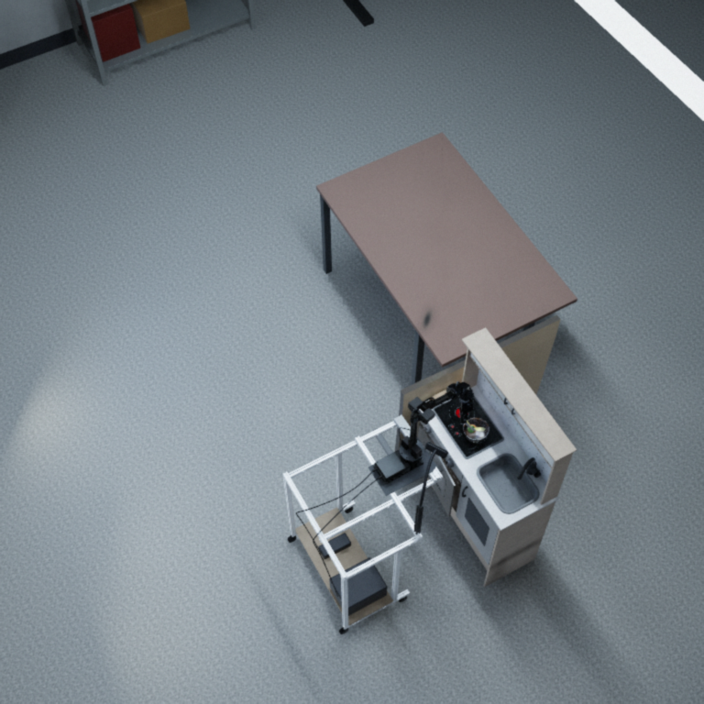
* **depth order pixel 255,584 vs pixel 324,279 - farther:** pixel 324,279
* **closer to viewer pixel 355,427 vs the cabinet door located at 478,519:** cabinet door located at 478,519
* **pixel 535,603 or pixel 621,312 farther away:** pixel 621,312
* **distance camera to pixel 621,487 (metres):** 5.28
* **pixel 91,479 observed depth (metres):** 5.31
* **pixel 355,427 to the cabinet door located at 478,519 straight line (metres):** 1.00
* **Distance (pixel 621,487, pixel 621,312) (metres):** 1.02
* **estimated 3D distance, pixel 535,603 to pixel 324,279 (metres):** 2.04
